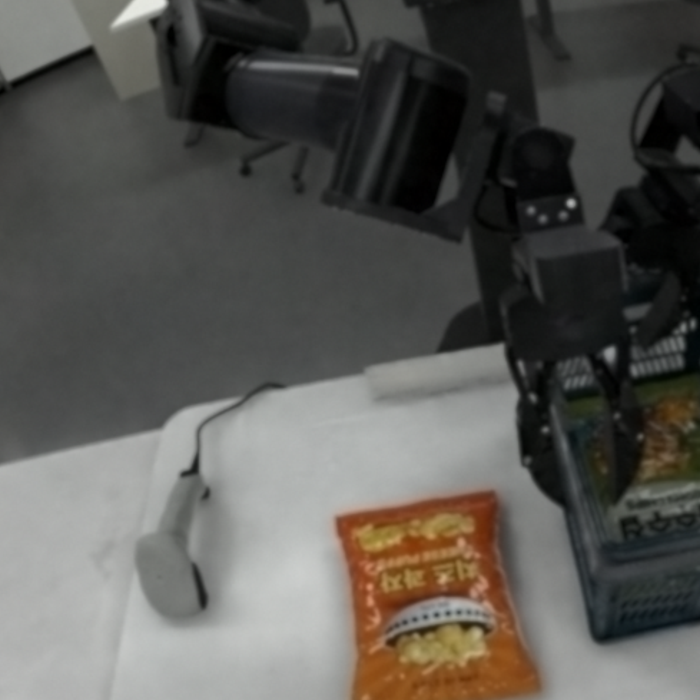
the grey scanner near (x=162, y=553) camera range (millimeters): 700
the point at (x=687, y=175) camera range (millimeters): 540
the point at (x=351, y=314) camera range (millimeters): 2222
the point at (x=360, y=523) camera range (millimeters): 719
the point at (x=324, y=291) camera range (millimeters): 2341
the point at (x=241, y=106) camera range (millimeters): 594
